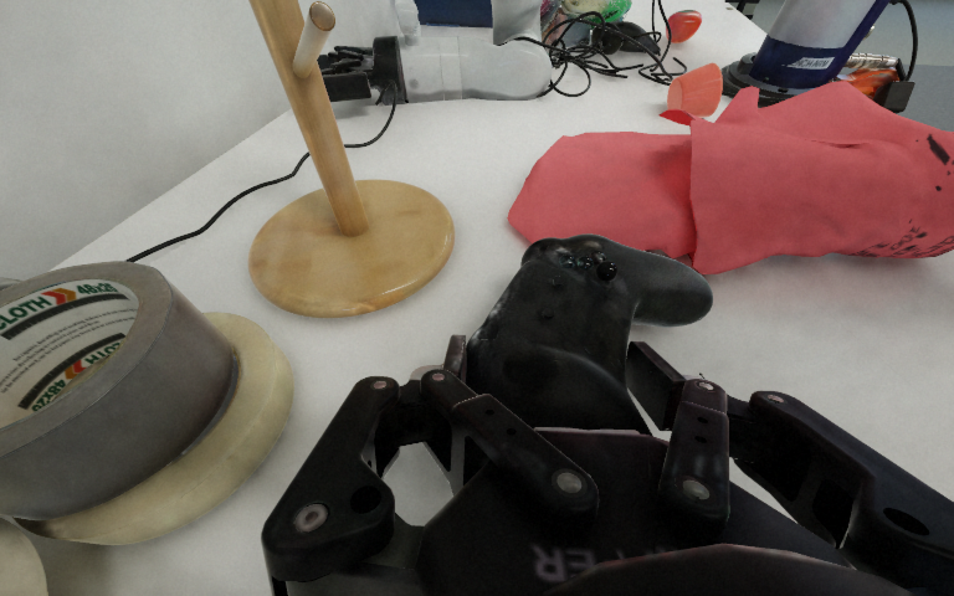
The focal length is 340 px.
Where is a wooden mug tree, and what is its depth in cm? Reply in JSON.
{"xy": [331, 239], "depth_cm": 27.1}
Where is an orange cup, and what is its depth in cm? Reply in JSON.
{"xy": [707, 88], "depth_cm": 39.8}
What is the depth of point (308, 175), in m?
0.364
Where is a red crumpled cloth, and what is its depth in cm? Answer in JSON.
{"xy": [892, 164], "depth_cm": 23.2}
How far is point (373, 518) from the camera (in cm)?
6.5
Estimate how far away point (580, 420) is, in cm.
12.1
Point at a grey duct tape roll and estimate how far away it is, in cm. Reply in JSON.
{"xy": [172, 380], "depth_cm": 14.4}
